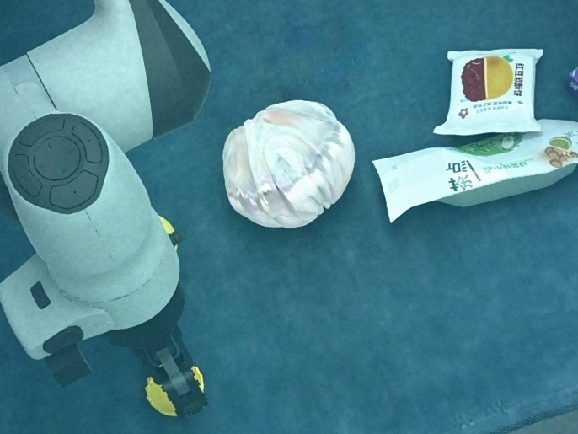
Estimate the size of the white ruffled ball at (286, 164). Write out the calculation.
Real size ≈ 11.2 cm
Opposite edges: (231, 205), (342, 124)
Size in pixels = √((342 - 231)² + (205 - 124)²) = 137 px
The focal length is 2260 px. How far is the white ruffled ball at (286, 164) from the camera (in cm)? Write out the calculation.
Distance = focal length · real size / size in pixels = 2260 · 11.2 / 137 = 184.8 cm
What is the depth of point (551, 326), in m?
1.818
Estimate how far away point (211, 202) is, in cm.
193.0
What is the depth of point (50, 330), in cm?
162.1
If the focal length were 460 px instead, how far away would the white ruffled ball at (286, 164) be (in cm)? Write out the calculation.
Distance = focal length · real size / size in pixels = 460 · 11.2 / 137 = 37.6 cm
